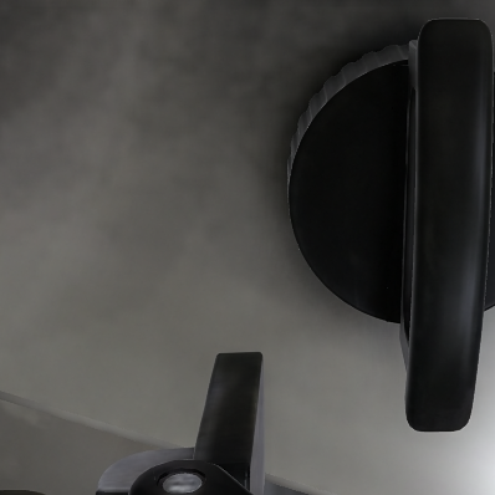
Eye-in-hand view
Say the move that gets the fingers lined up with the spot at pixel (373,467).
Left: 1.1 centimeters and down: 8.1 centimeters.

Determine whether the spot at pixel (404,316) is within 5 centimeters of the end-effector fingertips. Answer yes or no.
No.

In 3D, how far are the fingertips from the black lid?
4.9 centimeters.

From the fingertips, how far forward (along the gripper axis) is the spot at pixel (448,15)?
10.8 centimeters.

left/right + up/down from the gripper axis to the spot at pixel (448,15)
Right: 0.6 centimeters and up: 4.8 centimeters.

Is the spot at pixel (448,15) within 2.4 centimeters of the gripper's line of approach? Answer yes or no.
No.

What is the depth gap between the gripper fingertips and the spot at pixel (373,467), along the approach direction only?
11.0 centimeters.

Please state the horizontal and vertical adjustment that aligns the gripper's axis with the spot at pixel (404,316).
Left: 0.6 centimeters and down: 2.0 centimeters.

